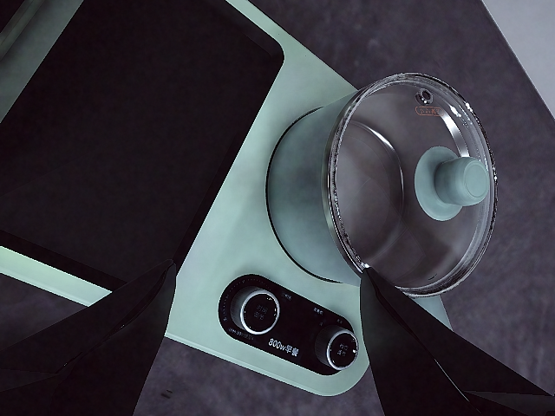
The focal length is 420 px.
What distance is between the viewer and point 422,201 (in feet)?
0.875

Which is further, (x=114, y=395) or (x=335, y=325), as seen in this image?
(x=335, y=325)

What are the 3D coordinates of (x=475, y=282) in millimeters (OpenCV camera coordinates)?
(253, 95, 530)

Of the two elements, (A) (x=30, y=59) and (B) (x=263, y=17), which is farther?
(B) (x=263, y=17)

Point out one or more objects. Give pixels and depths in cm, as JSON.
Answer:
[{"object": "small green pot", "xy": [310, 212], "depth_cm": 27.9}, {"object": "glass pot lid", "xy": [388, 207], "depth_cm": 26.0}]

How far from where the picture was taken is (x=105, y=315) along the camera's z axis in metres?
0.091

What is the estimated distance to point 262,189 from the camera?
1.086ft

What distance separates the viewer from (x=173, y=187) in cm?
30.9

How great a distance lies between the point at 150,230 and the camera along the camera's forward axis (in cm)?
30.1

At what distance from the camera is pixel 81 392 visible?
7.9cm

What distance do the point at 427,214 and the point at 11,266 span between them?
261 mm

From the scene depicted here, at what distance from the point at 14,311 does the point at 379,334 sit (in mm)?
294

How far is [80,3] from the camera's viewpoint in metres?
0.273

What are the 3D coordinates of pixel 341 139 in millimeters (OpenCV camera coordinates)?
(39, -42, 256)

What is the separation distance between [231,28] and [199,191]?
0.441 feet

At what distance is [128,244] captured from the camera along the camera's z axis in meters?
0.294

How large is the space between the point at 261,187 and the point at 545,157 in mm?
496

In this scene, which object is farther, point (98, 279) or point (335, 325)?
point (335, 325)
